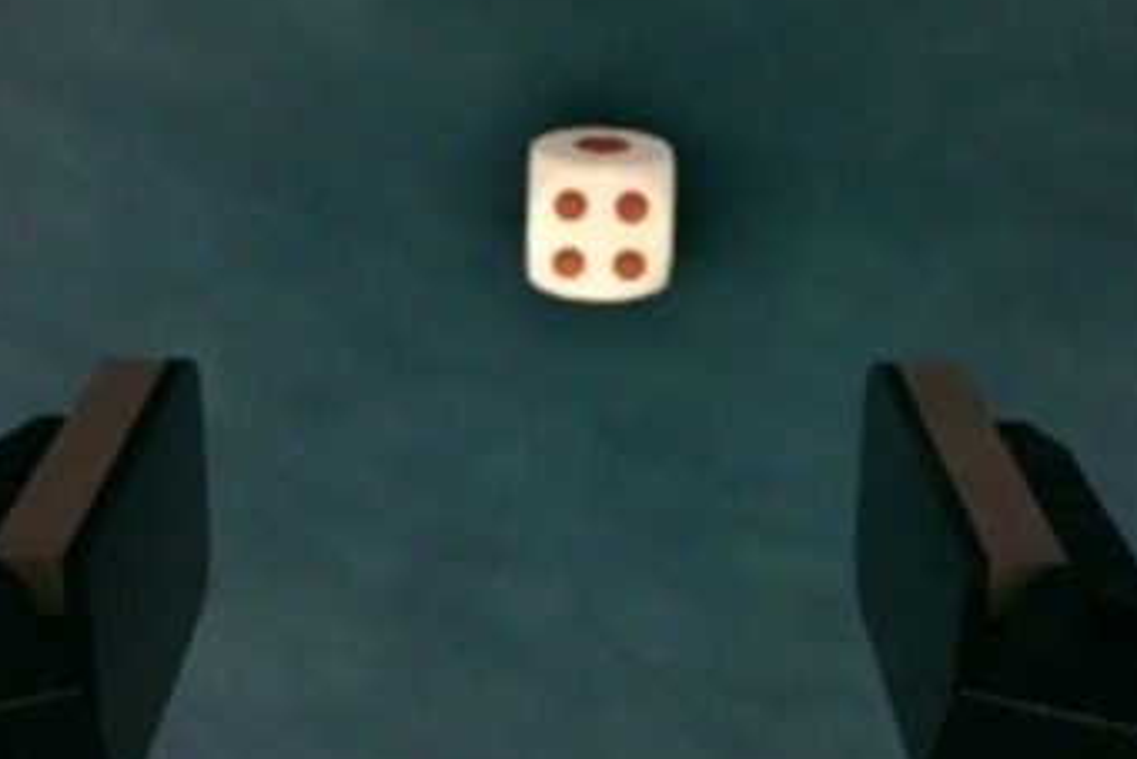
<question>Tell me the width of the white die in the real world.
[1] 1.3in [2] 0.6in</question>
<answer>2</answer>
